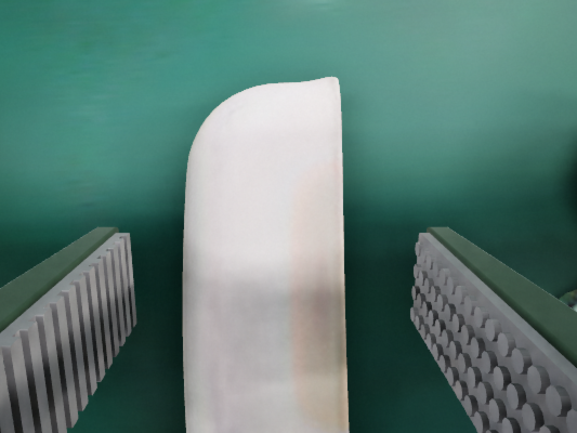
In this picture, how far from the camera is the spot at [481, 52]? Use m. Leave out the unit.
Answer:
0.149
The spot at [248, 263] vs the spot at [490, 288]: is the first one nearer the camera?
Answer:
No.
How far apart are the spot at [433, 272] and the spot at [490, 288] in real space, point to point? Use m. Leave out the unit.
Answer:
0.019
